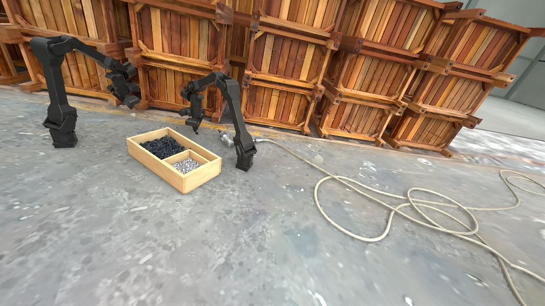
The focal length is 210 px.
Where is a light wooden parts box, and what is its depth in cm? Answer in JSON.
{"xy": [148, 161], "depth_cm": 84.3}
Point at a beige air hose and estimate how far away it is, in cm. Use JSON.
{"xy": [439, 227], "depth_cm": 90.4}
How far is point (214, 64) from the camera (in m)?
1.246
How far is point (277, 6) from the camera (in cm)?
114.3
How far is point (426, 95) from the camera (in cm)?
147.8
